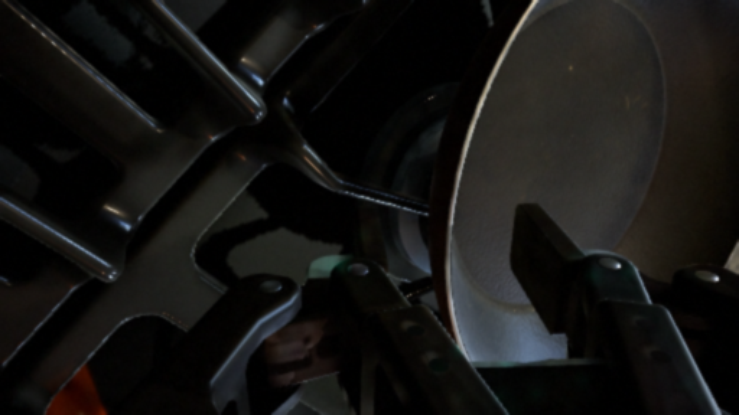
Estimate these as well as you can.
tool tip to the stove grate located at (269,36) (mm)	89
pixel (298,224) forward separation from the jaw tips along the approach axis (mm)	83
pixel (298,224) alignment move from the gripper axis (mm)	left by 49 and down by 33
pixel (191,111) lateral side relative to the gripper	left
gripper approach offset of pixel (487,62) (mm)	11
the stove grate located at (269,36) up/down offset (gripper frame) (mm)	up by 52
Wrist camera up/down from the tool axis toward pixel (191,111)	up
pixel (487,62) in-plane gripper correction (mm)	right by 12 and up by 48
